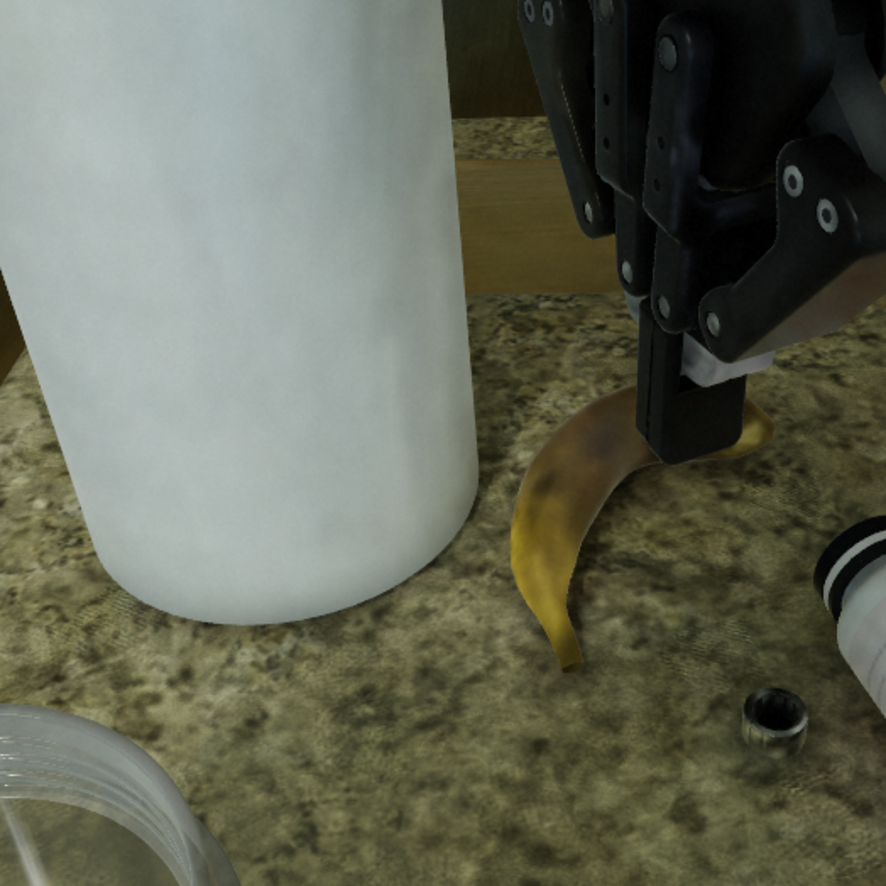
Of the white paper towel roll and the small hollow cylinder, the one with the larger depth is the small hollow cylinder.
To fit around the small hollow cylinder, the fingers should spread 20 millimeters.
